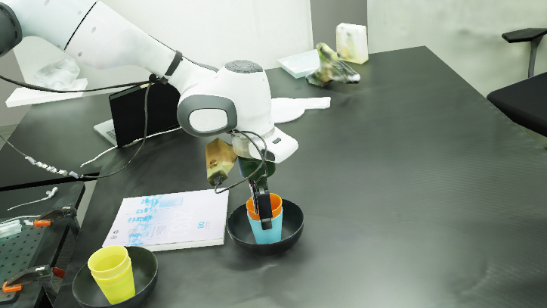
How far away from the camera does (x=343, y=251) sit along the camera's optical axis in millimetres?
1120

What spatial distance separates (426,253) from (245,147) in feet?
1.437

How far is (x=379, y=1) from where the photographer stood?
275.5 centimetres

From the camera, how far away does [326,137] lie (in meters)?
1.560

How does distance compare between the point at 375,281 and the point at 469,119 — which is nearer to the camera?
the point at 375,281

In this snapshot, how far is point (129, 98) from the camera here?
5.063 ft

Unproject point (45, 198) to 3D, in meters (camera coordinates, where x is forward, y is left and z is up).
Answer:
(1.391, 0.610, -0.119)

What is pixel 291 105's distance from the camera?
1.766 metres

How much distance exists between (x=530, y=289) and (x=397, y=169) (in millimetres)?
471

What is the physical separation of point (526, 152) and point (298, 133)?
0.633 m

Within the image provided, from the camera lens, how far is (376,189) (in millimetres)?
1302

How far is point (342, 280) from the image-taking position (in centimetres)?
104.8

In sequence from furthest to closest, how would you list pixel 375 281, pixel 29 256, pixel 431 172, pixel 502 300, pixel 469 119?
pixel 469 119 → pixel 431 172 → pixel 29 256 → pixel 375 281 → pixel 502 300

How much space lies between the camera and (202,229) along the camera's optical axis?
1212 mm

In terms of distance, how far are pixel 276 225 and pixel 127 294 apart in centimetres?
33.3

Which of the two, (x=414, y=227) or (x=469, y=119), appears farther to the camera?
(x=469, y=119)

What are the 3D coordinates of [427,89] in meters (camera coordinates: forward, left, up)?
(1.765, -0.518, 0.217)

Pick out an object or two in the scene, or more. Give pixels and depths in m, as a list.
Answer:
- white round paddle board (280, 107): 1.765 m
- yellow cup (105, 259): 1.059 m
- pale upright packet (356, 43): 1.998 m
